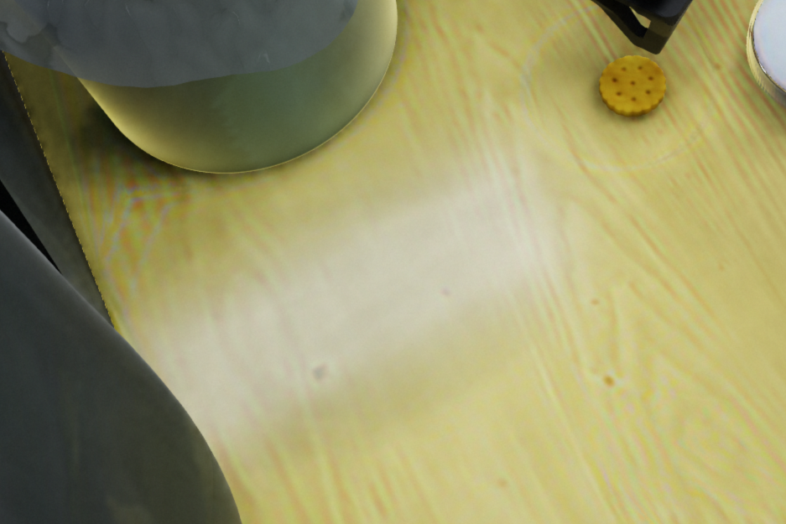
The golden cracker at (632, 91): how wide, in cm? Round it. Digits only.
3

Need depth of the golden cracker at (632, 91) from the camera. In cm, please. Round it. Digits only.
82

